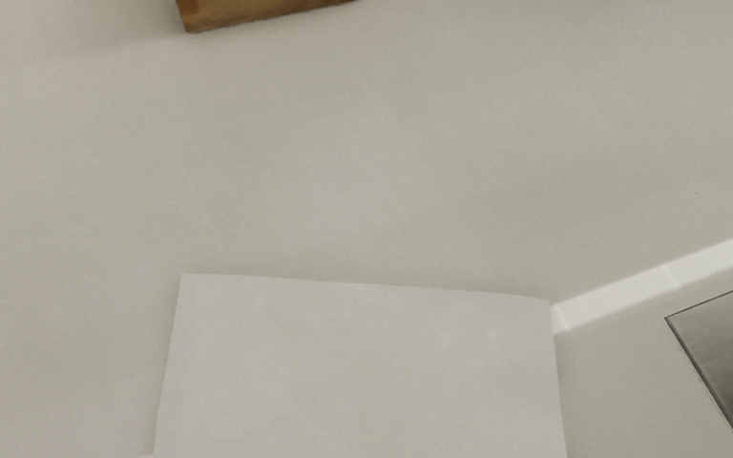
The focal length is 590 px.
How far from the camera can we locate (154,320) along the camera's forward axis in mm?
191

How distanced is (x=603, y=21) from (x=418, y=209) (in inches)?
4.99

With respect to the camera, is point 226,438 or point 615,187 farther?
point 615,187

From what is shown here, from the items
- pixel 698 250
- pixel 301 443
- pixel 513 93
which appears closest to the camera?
pixel 301 443

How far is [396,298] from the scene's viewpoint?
0.19 metres

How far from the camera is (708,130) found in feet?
0.76

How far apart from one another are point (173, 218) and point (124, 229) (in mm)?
17

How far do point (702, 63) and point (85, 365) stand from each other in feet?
0.86

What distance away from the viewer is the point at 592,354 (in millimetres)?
189

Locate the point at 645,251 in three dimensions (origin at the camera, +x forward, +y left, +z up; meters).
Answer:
(0.206, -0.098, -0.008)

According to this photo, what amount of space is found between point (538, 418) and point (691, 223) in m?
0.09

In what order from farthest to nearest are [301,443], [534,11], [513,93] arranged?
[534,11], [513,93], [301,443]

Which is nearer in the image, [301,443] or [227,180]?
[301,443]

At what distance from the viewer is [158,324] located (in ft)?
0.62

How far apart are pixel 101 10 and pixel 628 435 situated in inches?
10.24

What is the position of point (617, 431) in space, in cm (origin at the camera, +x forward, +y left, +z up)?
(17.8, -7.6, -6.1)

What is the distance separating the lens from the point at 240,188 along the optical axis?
214 mm

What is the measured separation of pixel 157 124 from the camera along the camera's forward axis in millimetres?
227

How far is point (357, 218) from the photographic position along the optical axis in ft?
0.69

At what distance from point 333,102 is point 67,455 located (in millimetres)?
151

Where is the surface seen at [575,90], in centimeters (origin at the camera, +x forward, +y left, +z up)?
(23.8, -8.5, 5.6)

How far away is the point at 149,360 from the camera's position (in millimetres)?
185
